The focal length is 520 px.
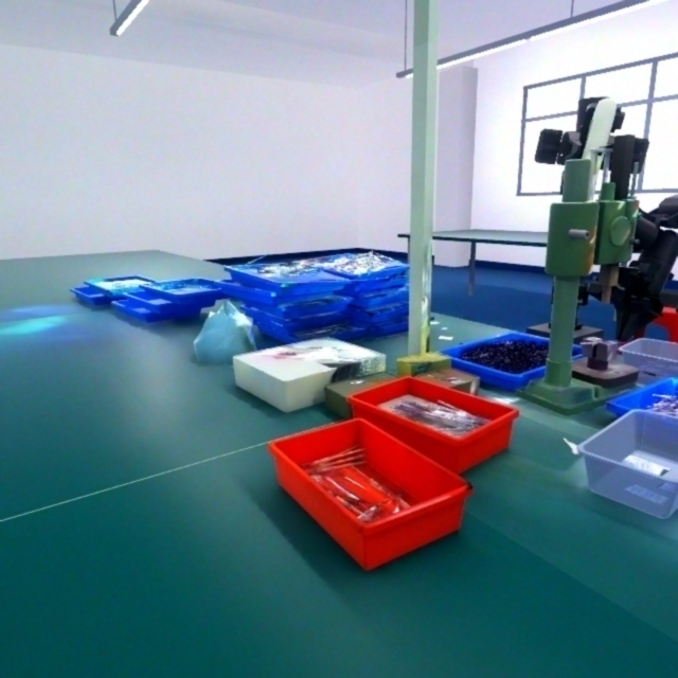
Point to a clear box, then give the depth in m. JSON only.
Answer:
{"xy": [612, 441], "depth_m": 0.671}

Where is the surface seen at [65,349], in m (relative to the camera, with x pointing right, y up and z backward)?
(-0.683, -0.025, -1.297)

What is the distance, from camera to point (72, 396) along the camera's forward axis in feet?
3.184

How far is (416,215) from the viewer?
37.97 inches

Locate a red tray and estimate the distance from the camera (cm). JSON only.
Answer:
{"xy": [404, 529], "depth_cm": 50.6}

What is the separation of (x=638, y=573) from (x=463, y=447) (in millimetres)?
225

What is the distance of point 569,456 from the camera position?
0.713 meters

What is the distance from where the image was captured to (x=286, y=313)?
1.201m

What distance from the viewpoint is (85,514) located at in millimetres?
599

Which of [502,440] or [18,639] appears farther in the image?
[502,440]

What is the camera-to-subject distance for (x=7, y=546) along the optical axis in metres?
0.545

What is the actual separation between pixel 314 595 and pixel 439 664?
0.404 feet

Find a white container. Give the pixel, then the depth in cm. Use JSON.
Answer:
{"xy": [263, 377], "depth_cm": 91.2}

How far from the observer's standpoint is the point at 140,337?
1397mm

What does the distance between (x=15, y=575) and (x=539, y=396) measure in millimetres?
775

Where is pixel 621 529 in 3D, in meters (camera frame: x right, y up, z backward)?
(0.301, -0.203, -0.555)

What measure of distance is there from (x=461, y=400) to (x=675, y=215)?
0.508 m

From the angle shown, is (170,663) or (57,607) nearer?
(170,663)

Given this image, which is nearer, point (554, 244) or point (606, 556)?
point (606, 556)

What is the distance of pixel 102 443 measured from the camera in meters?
0.778

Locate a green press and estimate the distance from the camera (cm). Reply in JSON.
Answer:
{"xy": [596, 384], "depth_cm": 89.6}
